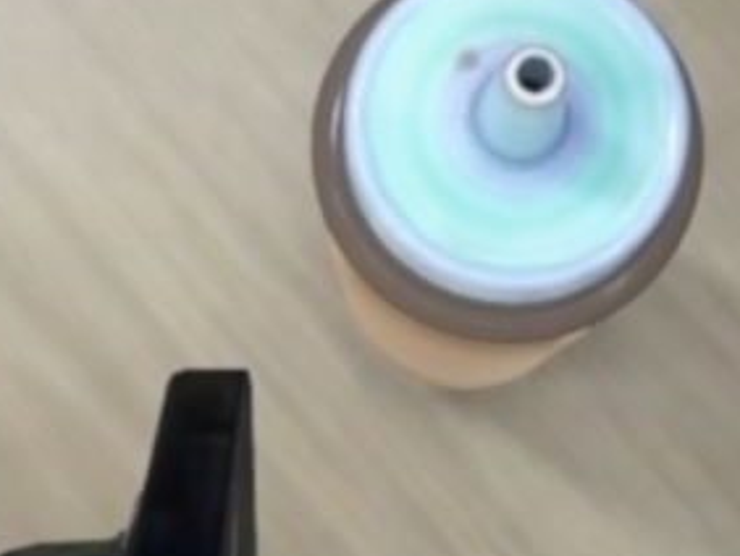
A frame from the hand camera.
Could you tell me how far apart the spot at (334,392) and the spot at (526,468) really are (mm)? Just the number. 40
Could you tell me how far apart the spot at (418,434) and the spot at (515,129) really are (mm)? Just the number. 168
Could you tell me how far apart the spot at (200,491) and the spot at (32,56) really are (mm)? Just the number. 238
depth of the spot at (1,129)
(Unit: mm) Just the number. 356
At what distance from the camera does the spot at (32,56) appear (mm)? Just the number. 358
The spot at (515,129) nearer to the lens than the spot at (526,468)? yes
